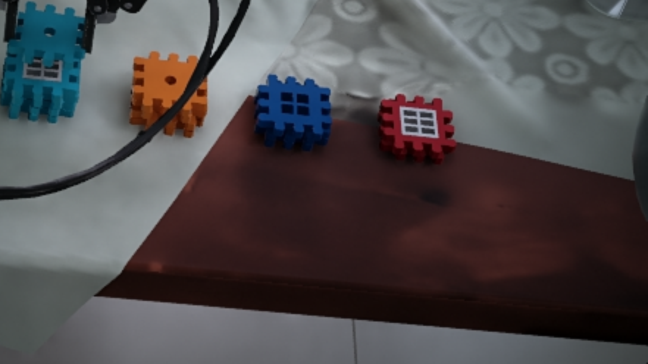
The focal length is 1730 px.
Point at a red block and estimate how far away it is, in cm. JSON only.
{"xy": [429, 119], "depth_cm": 114.4}
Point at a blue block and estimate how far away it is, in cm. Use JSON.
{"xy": [281, 91], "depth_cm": 113.2}
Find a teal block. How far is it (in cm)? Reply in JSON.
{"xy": [68, 27], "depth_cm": 109.3}
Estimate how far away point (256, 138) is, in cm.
113.0
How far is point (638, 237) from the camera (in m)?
1.125
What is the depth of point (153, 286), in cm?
106.5
